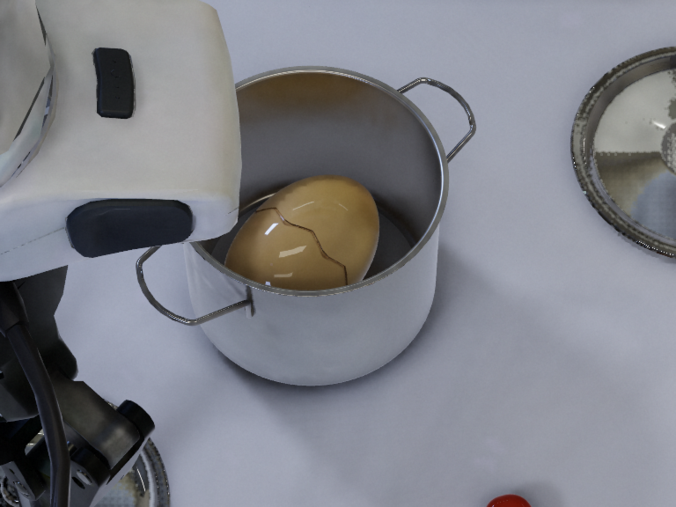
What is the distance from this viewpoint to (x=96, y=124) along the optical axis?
0.502 meters

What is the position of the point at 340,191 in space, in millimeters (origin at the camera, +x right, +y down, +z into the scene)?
(1, -22, 721)

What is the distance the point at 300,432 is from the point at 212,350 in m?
0.046

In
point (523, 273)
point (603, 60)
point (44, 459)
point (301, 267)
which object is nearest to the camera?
point (44, 459)

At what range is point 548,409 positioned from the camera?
0.725 meters

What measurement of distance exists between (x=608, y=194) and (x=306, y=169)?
0.373 feet

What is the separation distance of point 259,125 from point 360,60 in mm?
84

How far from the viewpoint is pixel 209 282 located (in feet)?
2.282

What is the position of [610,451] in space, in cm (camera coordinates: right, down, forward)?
(9.5, 6.9, 71.6)

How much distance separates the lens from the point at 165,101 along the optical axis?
1.676ft

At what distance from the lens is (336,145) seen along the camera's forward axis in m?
0.755

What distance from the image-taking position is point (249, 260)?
0.710 meters

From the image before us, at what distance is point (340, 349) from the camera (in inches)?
27.80

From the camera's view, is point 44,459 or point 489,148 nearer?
point 44,459

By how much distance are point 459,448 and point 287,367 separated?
0.217 feet

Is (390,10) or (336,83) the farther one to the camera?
(390,10)

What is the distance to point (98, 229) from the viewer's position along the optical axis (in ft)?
1.658
